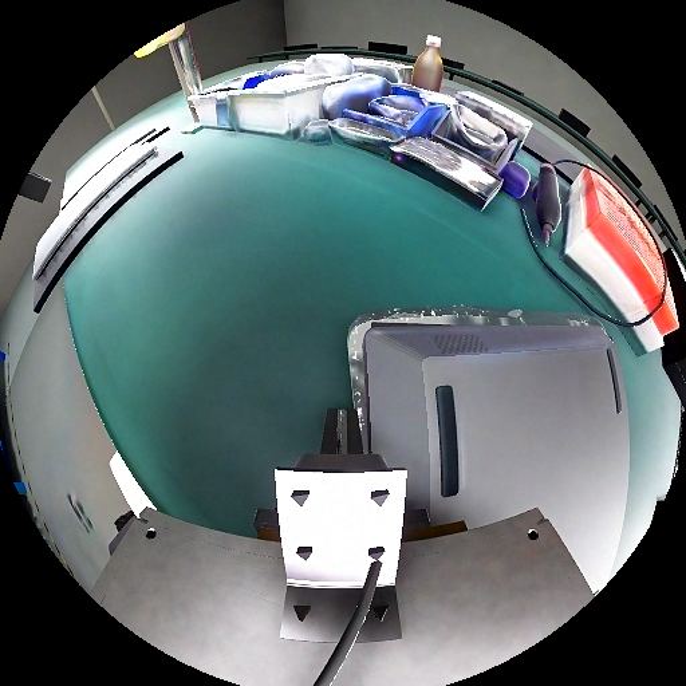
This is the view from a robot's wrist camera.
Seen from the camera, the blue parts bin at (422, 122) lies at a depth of 9.4 in.
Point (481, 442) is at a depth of 4.5 in.
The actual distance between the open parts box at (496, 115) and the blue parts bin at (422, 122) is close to 5.8 in.
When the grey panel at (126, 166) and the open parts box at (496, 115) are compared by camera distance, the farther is the grey panel.
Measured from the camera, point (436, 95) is 8.7 in away.
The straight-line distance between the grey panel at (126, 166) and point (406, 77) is 25.2 in.
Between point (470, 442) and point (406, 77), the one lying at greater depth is point (406, 77).
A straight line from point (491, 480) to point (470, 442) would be 1.1 in long.
